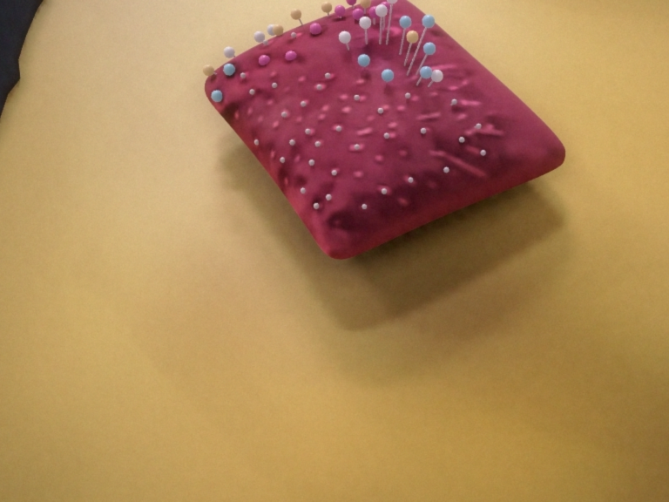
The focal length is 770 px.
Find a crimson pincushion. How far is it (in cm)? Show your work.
Pixel: (354, 98)
Endpoints: (309, 21), (453, 211)
Size in the image = √((453 − 309)² + (211 − 21)²) = 238 px
Real size ≈ 7.7 cm
Distance from the camera = focal length × real size ÷ size in the image = 770 × 7.7 ÷ 238 = 24.9 cm
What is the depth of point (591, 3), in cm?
32.1
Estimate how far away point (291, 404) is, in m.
0.219
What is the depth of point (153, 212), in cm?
24.9
